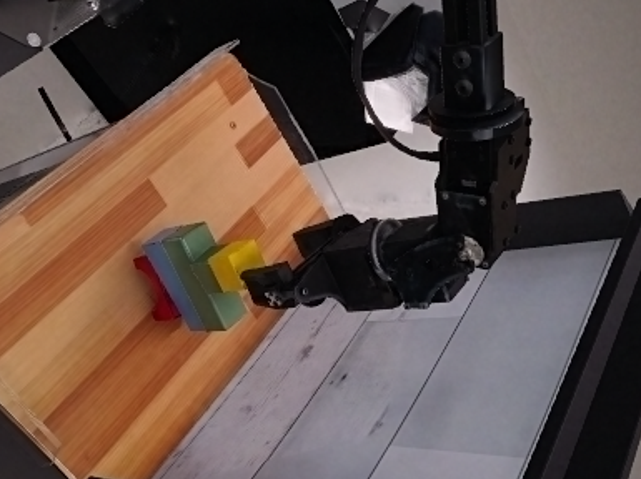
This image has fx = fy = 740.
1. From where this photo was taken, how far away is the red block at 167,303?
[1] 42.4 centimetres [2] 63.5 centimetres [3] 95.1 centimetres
[2] 63.5 centimetres
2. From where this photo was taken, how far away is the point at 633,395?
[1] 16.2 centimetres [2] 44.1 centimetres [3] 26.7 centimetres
[2] 44.1 centimetres
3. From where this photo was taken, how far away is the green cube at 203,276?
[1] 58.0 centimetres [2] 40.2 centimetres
[1] 58.0 centimetres
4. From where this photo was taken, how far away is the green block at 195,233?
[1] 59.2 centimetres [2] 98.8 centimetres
[1] 59.2 centimetres
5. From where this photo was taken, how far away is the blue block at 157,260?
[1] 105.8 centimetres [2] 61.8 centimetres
[2] 61.8 centimetres
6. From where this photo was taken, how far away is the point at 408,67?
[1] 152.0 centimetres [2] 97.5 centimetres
[2] 97.5 centimetres
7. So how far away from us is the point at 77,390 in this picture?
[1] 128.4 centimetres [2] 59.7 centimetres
[2] 59.7 centimetres
